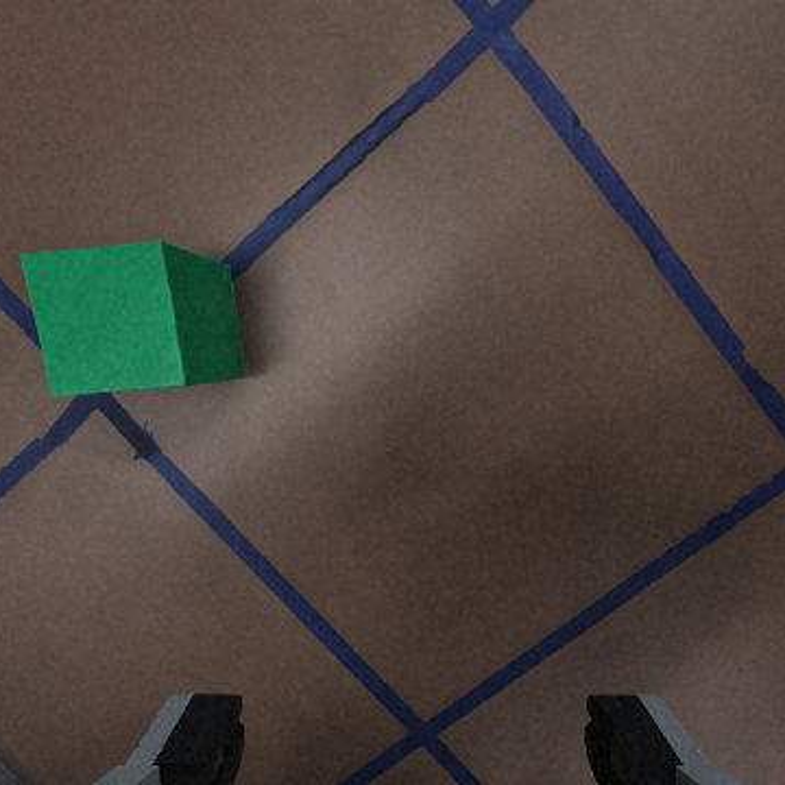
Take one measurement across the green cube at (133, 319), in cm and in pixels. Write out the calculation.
Actual span ≈ 4.8 cm
Edge pixels: (126, 244), (140, 389)
Apparent span = √((140 − 126)² + (389 − 244)²) = 146 px
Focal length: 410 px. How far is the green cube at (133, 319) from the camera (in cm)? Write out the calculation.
Distance = focal length × actual span ÷ apparent span = 410 × 4.8 ÷ 146 = 13.5 cm
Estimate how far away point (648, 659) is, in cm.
21.0
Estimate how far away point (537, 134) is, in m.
0.17
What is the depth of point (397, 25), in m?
0.17
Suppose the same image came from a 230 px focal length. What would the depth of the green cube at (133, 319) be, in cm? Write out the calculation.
Distance = focal length × actual span ÷ apparent span = 230 × 4.8 ÷ 146 = 7.6 cm
